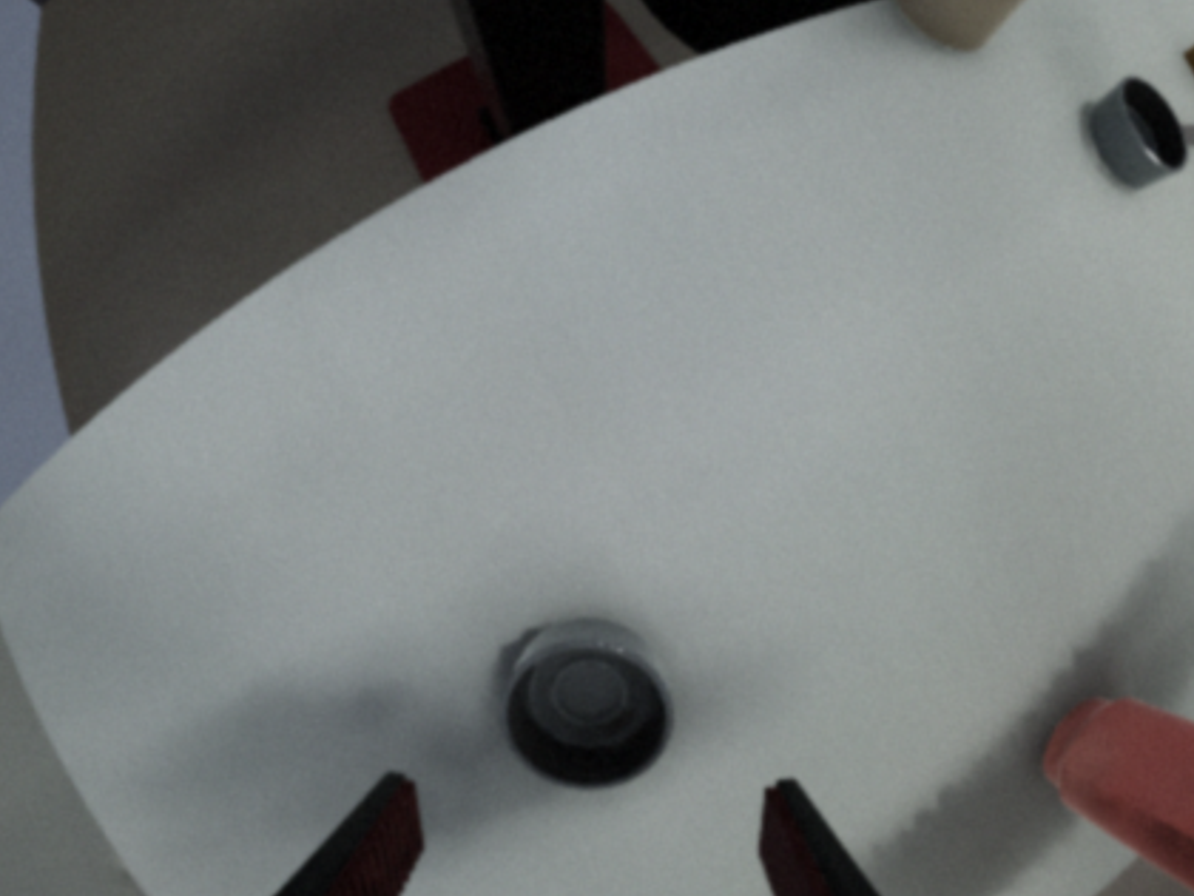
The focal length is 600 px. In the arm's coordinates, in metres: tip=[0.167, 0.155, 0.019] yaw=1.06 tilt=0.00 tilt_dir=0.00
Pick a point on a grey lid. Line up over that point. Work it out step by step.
Grey lid: at (601, 718)
Spot straight below the gripper: (597, 702)
Gap right in the picture ≈ 0.001 m
Gap up in the picture ≈ -0.005 m
Picture right, in the arm's axes = (cos(yaw), sin(yaw)) = (cos(1.06), sin(1.06)) = (0.489, 0.872)
Picture up, in the arm's axes = (-sin(yaw), cos(yaw)) = (-0.872, 0.489)
Move = gap right · picture right + gap up · picture up = 0.001 · (0.489, 0.872) + (-0.005) · (-0.872, 0.489) = (0.005, -0.002) m
Goal = tip + move = (0.167, 0.155) + (0.005, -0.002) = (0.172, 0.153) m
Length of the move = √(0.005² + (-0.002)²) = 0.005 m
Lined up before the move (within 0.02 m)? 0.005 < 0.02, so yes
